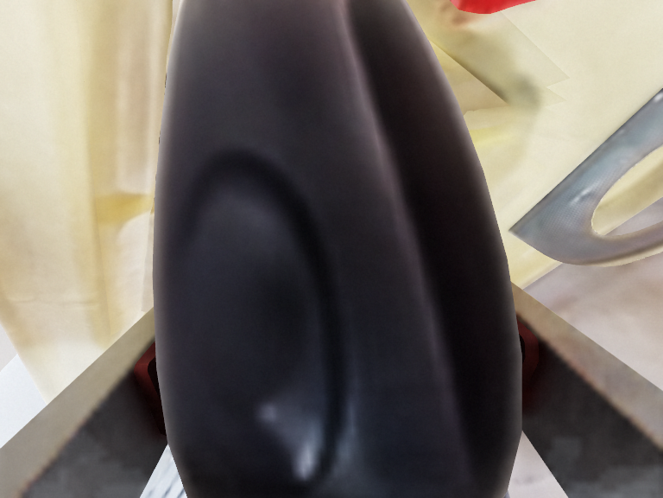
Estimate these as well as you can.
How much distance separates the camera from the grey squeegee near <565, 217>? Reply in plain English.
Around 20.0 cm.
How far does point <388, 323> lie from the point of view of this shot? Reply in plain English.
Somewhere near 2.6 cm.
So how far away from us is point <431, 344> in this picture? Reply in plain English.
Estimated at 2.6 cm.
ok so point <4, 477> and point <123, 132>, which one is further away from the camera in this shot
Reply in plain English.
The farther one is point <123, 132>.
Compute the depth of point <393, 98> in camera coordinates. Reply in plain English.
The depth is 3.2 cm.
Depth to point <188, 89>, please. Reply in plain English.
Point <188, 89> sits about 3.6 cm away.
